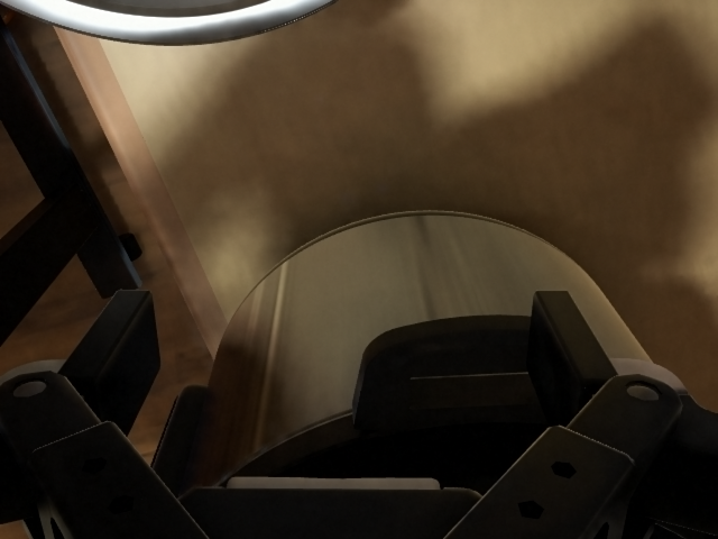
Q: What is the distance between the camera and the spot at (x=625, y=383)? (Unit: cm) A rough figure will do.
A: 11 cm.
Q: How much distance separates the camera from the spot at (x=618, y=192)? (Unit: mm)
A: 430 mm.
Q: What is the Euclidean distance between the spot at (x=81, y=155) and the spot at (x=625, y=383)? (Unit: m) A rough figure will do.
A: 1.23 m.
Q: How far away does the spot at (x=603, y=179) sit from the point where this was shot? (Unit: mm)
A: 425 mm.
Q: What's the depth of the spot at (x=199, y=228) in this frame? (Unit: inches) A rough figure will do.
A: 17 in.
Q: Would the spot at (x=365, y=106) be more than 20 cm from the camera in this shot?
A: Yes.
